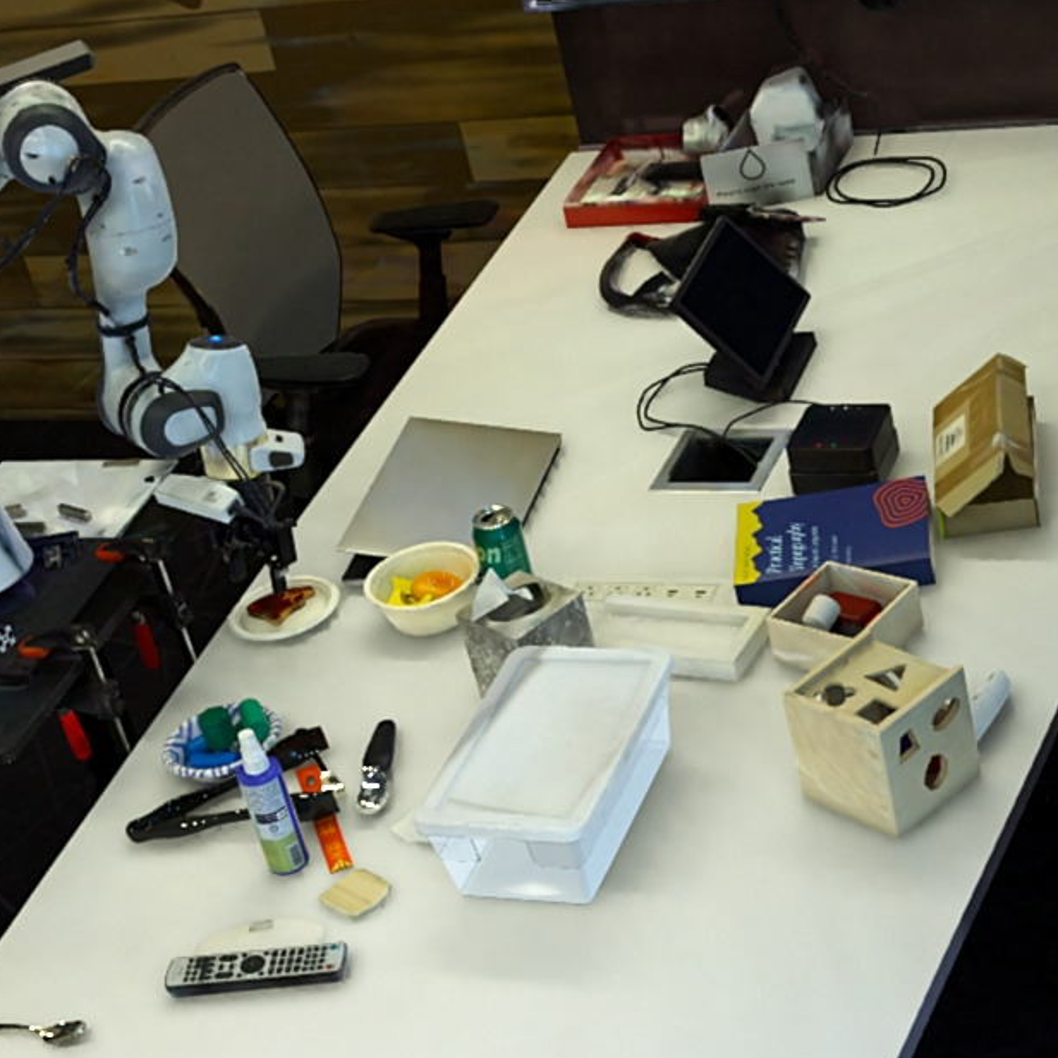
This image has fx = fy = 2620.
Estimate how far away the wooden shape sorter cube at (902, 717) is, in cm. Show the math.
True size ≈ 23.2 cm
Edges: (802, 794), (963, 671)
Size in pixels = √((963 - 802)² + (794 - 671)²) = 203 px
Distance = focal length · true size / size in pixels = 2620 · 23.2 / 203 = 299.4 cm
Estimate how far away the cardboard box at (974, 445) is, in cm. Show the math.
True size ≈ 12.8 cm
Edges: (932, 447), (1035, 443)
Size in pixels = √((1035 - 932)² + (447 - 443)²) = 103 px
Distance = focal length · true size / size in pixels = 2620 · 12.8 / 103 = 325.6 cm
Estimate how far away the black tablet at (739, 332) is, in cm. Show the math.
True size ≈ 20.5 cm
Edges: (707, 387), (779, 266)
Size in pixels = √((779 - 707)² + (387 - 266)²) = 141 px
Distance = focal length · true size / size in pixels = 2620 · 20.5 / 141 = 380.9 cm
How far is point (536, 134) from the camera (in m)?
4.954
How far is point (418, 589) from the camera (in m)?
3.393
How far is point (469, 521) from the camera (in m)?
3.522
